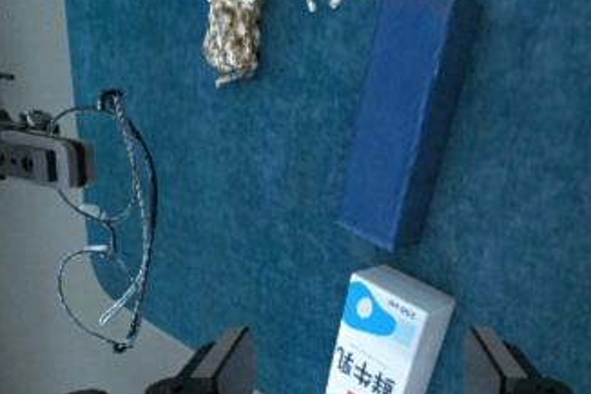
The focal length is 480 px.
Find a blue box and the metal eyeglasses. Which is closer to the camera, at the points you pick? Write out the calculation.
Blue box: at (470, 19), depth ≈ 27.5 cm
Metal eyeglasses: at (106, 182), depth ≈ 22.1 cm
Comparison: 22.1 < 27.5
Answer: metal eyeglasses
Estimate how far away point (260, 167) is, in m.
0.435
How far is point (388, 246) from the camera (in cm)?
31.3
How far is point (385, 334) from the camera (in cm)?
32.5
